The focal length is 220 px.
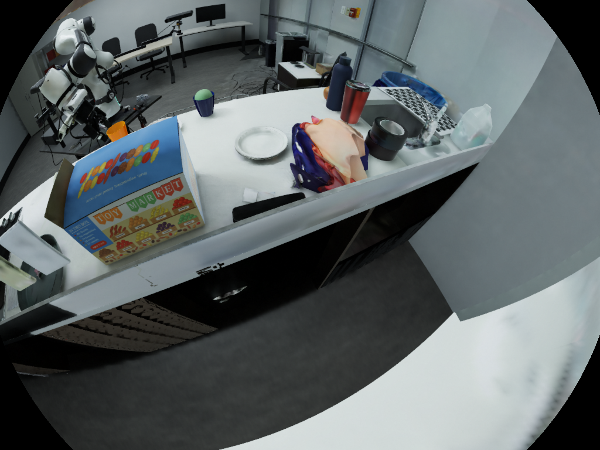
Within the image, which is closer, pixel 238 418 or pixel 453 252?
pixel 238 418

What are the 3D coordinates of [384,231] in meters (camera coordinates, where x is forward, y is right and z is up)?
(1.563, 0.633, -0.050)

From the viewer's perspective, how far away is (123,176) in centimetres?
29.8

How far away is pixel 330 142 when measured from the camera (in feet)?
1.76

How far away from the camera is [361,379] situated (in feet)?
3.33

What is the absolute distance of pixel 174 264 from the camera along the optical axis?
1.134 ft

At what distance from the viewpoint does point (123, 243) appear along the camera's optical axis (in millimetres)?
359

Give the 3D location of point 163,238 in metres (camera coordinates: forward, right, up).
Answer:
(0.419, -0.298, -0.030)

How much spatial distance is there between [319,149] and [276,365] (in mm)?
1094

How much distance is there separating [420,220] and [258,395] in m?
1.36

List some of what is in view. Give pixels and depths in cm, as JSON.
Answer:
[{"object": "small white plate", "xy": [259, 142], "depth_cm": 60.8}, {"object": "crumpled cloth", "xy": [333, 146], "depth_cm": 53.2}, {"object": "red tumbler", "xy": [349, 102], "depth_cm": 65.5}, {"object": "plastic jug", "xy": [471, 136], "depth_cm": 70.4}, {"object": "colourful box", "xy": [107, 202], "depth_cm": 27.6}, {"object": "tape roll", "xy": [379, 154], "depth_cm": 62.1}]

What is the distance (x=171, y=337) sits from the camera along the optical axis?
2.659 feet

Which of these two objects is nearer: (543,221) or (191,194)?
(191,194)

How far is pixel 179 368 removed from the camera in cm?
93.4

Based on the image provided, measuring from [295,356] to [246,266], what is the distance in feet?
2.43

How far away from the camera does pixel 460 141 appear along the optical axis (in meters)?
0.76

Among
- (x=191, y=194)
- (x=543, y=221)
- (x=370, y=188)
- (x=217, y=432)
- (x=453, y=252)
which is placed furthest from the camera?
(x=453, y=252)

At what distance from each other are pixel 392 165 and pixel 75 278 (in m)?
0.96
